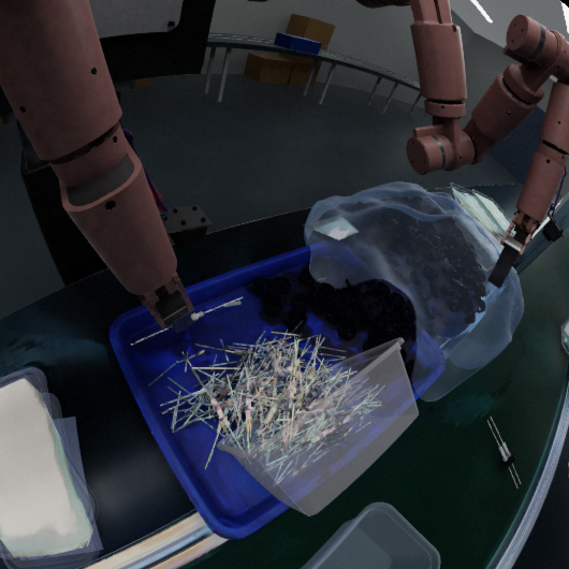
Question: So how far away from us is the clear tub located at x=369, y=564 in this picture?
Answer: It's roughly 21.7 centimetres from the lens.

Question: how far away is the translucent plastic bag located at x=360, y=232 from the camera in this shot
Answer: That's 44.5 centimetres.

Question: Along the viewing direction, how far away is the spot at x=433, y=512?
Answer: 27.0 centimetres from the camera.

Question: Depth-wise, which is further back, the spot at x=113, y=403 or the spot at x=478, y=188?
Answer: The spot at x=478, y=188, it's more distant.

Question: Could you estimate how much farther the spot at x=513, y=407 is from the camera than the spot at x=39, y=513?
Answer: 26.4 centimetres, approximately.

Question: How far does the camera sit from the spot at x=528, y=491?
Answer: Estimated at 31.1 centimetres.

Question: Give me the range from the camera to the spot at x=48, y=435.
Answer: I'd say 20.0 centimetres.

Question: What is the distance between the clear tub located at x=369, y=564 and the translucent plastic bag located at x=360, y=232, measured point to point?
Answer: Around 44.2 centimetres.

